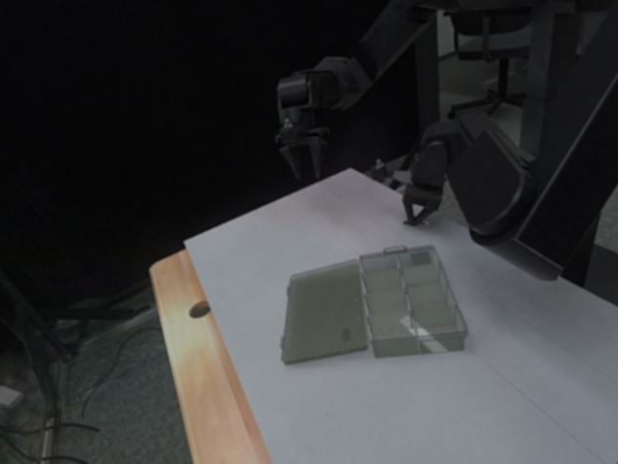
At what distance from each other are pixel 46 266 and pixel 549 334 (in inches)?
69.77

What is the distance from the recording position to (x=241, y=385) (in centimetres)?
56.5

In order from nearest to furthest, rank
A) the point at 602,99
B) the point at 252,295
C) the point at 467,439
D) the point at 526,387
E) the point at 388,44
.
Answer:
the point at 602,99 < the point at 467,439 < the point at 526,387 < the point at 252,295 < the point at 388,44

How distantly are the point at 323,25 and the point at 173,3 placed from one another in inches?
25.21

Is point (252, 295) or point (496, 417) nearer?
point (496, 417)

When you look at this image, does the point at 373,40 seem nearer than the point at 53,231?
Yes

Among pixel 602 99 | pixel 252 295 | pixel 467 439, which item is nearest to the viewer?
pixel 602 99

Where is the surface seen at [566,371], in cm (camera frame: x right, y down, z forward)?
(31.6, 17.2, 48.7)

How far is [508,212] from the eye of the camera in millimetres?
398

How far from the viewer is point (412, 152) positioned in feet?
6.635

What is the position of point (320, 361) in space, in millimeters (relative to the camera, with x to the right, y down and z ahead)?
(16, 192, 572)

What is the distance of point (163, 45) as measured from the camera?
1.385 meters

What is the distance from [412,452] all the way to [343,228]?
0.481m

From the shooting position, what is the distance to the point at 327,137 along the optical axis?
1.943 m

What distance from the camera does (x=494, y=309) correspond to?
585 millimetres

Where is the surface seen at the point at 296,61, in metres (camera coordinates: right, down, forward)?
(-0.055, -0.747, 1.671)

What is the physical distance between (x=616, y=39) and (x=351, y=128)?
161.1 cm

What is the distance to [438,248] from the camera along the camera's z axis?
2.377 ft

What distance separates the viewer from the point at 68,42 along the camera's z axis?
1.252 m

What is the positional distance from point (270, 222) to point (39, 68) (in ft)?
3.385

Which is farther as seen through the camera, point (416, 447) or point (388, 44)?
point (388, 44)

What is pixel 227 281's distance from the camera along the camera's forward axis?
2.551 feet

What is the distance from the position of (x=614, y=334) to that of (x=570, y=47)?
1.721 feet
